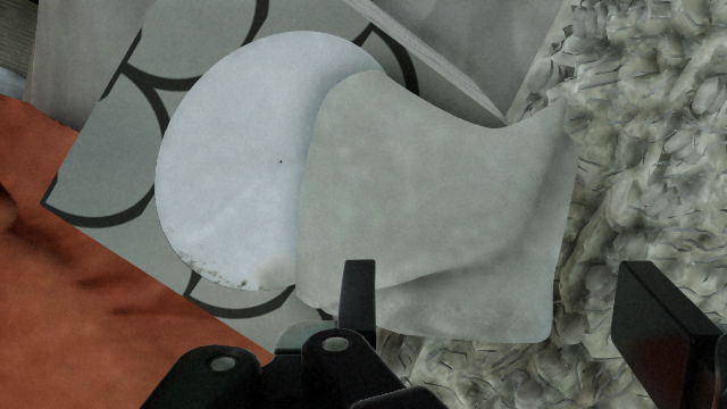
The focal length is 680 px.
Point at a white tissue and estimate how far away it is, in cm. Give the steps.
Pixel: (460, 191)
Edge pixels: (301, 189), (565, 227)
Apparent size = √((565 - 301)² + (227 - 189)²) = 267 px
True size ≈ 7.9 cm
Depth = focal length · true size / apparent size = 680 · 7.9 / 267 = 20.1 cm
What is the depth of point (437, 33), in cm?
31.8
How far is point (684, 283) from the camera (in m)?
0.224
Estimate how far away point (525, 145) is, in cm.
18.0
